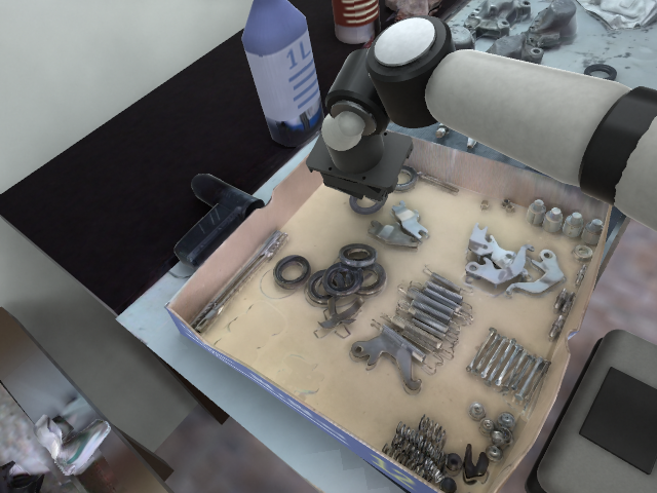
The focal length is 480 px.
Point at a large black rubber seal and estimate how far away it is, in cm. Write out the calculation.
Pixel: (300, 261)
Edges: (273, 272), (311, 272)
Span in pixels = 311 - 273 = 38 px
Actual span ≈ 4.5 cm
Distance = focal length × actual span / span in pixels = 480 × 4.5 / 38 = 56.8 cm
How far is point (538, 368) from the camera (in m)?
0.458
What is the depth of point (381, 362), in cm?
48.4
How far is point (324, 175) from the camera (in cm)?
52.2
